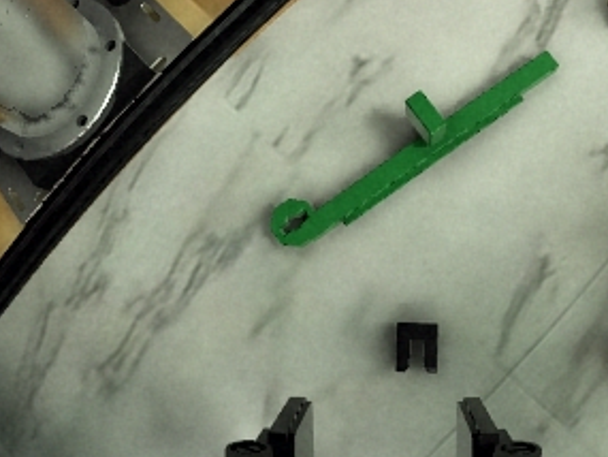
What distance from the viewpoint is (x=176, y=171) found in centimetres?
39.1

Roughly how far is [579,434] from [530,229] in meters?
0.133

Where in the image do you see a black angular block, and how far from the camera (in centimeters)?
[432,357], 32.3 centimeters

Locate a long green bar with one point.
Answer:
[363,197]

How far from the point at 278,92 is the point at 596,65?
215 millimetres

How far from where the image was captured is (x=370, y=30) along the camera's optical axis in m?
0.379

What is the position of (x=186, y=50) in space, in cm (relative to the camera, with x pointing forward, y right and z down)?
(38.0, -8.1, -11.9)

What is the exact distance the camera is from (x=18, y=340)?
40.0cm

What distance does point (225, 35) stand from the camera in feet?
1.234

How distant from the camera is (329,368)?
0.354 metres

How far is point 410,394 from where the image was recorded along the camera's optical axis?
0.343 meters

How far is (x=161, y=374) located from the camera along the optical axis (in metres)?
0.375

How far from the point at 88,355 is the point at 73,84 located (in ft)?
0.595

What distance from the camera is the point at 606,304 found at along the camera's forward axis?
326 mm

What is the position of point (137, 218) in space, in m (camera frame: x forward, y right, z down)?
(0.392, -0.114, -0.006)
